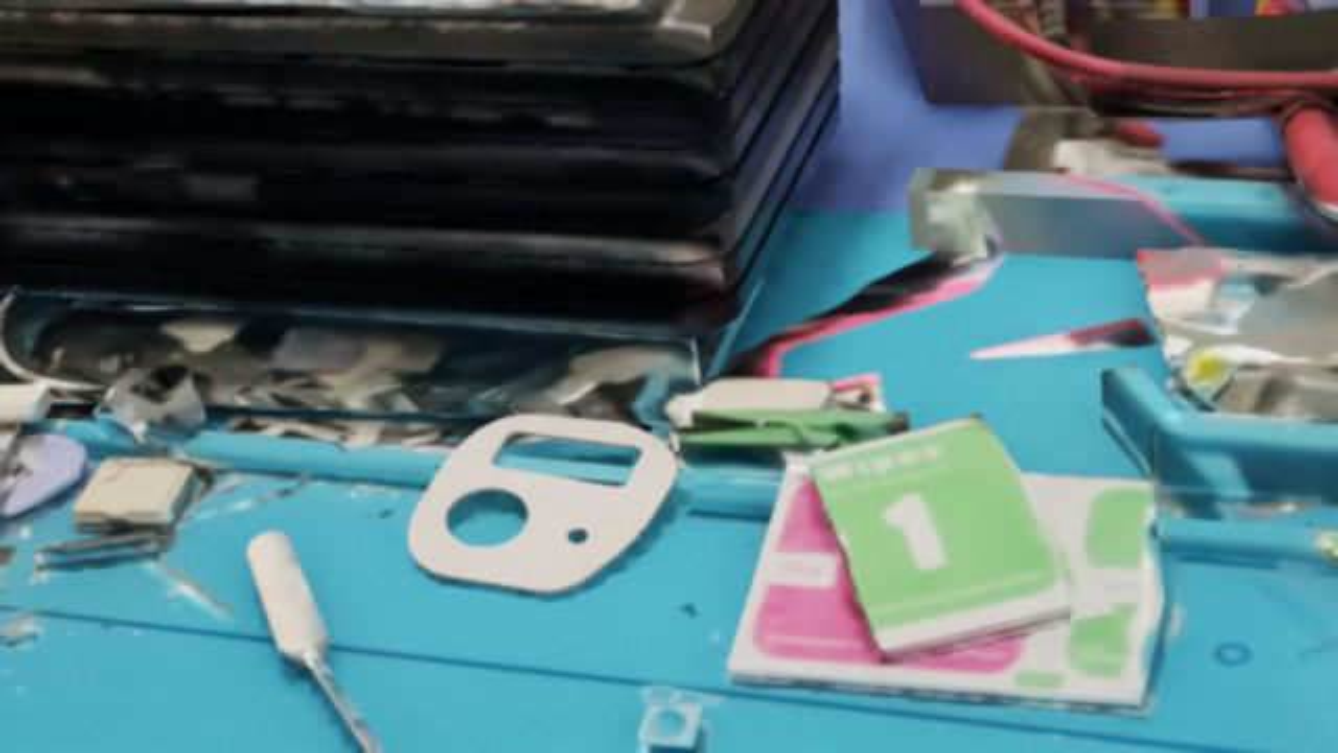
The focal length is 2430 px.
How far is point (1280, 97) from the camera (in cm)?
36.1
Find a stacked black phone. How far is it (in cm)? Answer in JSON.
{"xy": [444, 126], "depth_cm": 34.1}
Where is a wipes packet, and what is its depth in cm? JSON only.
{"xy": [1098, 565], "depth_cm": 29.8}
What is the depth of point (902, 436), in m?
0.318
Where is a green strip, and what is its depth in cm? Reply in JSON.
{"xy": [743, 438], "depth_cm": 32.3}
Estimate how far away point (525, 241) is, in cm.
34.8
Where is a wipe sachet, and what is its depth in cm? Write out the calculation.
Position in the image: (925, 559)
Edge pixels: (846, 564), (1036, 502)
Size in the image = √((1036 − 846)² + (564 − 502)²) = 200 px
True size ≈ 2.6 cm
Distance from the camera = focal length × true size / size in the image = 2430 × 2.6 / 200 = 31.6 cm
